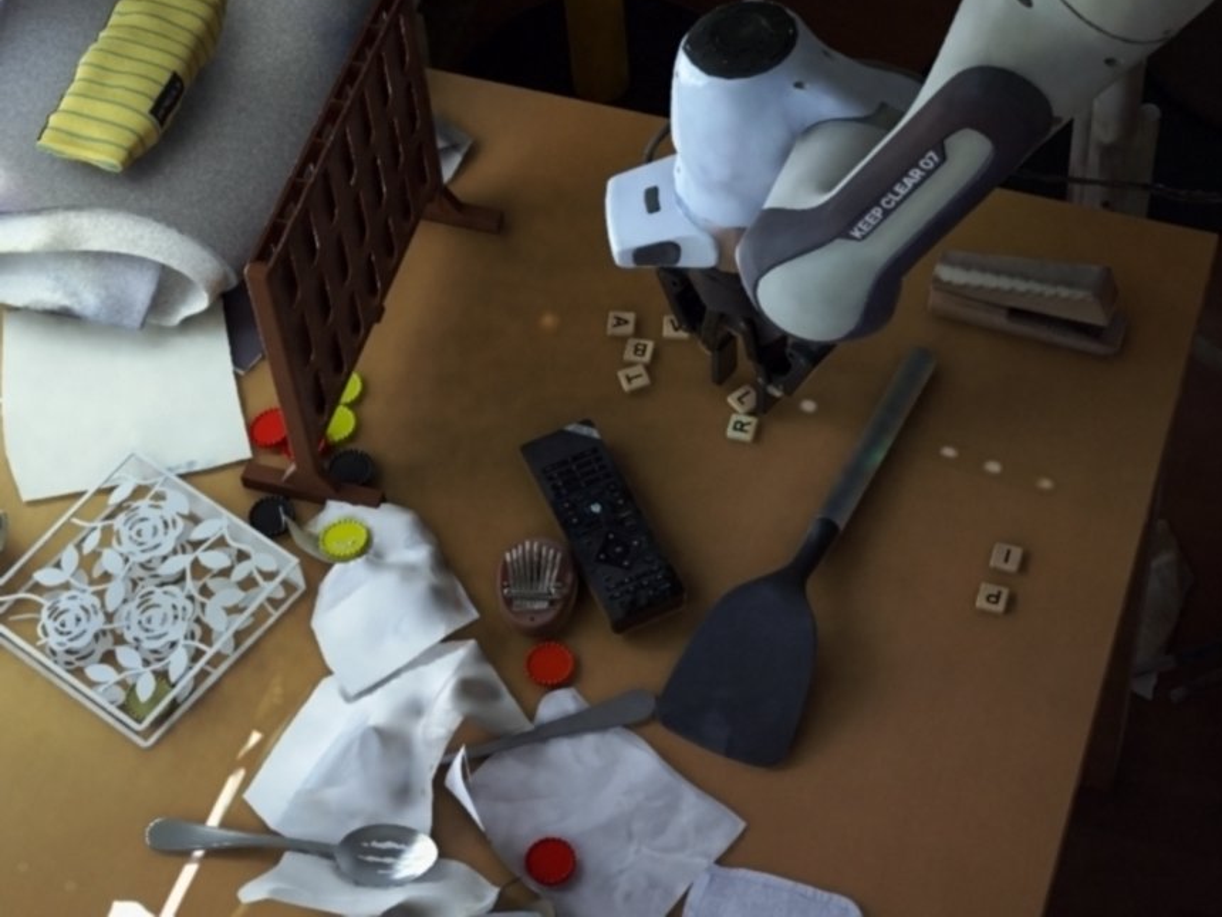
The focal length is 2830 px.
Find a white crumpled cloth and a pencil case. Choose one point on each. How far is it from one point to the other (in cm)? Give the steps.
White crumpled cloth: pixel (368, 587), depth ≈ 184.8 cm
Pencil case: pixel (171, 12), depth ≈ 201.3 cm
Offset across the image ≈ 42.9 cm
Depth offset = 201.3 - 184.8 = 16.5 cm
Straight-line distance = sqrt(offset across the image^2 + depth offset^2) = sqrt(42.9^2 + 16.5^2) = 46.0 cm
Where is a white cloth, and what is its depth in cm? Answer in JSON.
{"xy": [516, 803], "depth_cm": 178.7}
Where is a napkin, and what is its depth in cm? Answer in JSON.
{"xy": [375, 752], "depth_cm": 175.8}
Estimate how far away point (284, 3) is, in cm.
209.3
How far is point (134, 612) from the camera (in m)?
1.847
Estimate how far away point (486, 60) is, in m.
3.140
